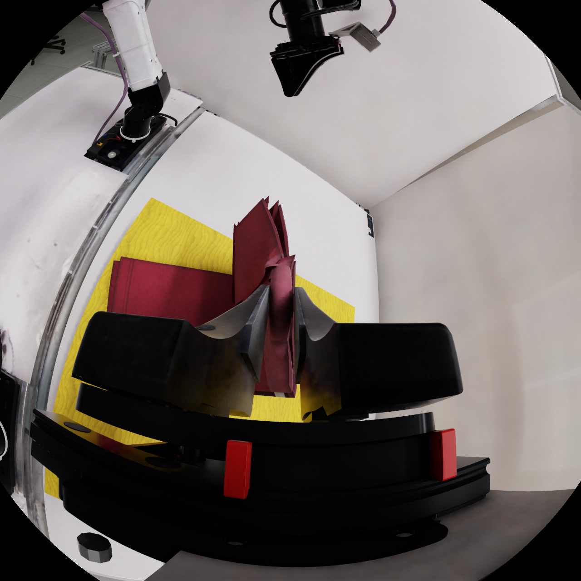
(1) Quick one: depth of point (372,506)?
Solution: Point (372,506) sits about 2.1 centimeters away.
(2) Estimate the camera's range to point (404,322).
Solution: 60.2 centimeters or so.
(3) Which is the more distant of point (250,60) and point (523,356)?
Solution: My answer is point (250,60).
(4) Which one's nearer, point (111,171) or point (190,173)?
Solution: The nearer one is point (111,171).
